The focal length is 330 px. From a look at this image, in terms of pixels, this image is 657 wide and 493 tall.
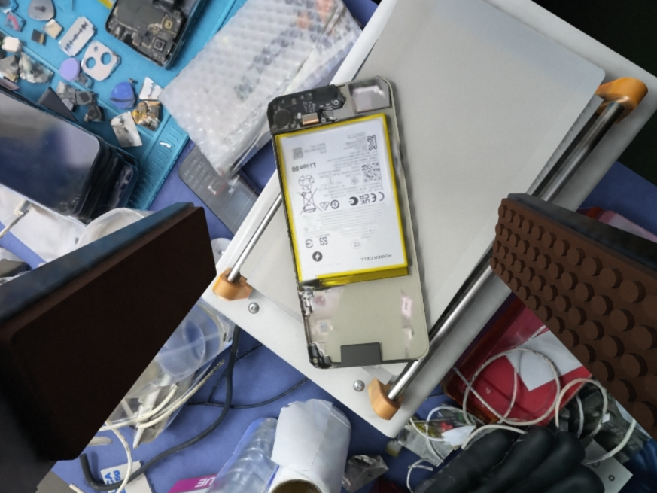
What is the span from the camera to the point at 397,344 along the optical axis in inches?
7.63

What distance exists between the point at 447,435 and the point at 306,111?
0.29 metres

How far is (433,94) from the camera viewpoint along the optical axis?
0.18 meters

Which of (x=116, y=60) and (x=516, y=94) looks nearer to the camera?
(x=516, y=94)

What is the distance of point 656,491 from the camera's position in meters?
0.27

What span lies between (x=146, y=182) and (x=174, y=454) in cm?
30.1

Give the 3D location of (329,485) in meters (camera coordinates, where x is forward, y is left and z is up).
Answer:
(0.239, -0.001, -0.176)

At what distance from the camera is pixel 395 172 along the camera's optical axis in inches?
7.35

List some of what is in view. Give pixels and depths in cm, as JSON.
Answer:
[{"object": "disassembled phone", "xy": [164, 2], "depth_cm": 32.1}, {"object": "disassembled smartphone", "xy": [379, 289], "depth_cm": 19.4}, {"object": "white paper roll", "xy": [315, 430], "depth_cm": 27.5}]

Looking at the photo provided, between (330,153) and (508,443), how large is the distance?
0.866ft

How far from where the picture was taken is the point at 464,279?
0.611 ft

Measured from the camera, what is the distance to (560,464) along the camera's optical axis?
22.8 cm

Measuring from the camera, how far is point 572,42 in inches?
7.35

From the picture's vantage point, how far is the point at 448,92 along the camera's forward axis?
0.18 m

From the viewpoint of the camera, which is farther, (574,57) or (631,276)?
(574,57)

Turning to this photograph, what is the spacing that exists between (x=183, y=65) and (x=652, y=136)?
4.034 feet

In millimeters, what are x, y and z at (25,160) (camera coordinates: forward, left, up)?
(307, 269, 77)

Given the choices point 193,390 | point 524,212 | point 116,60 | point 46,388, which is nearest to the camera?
point 46,388
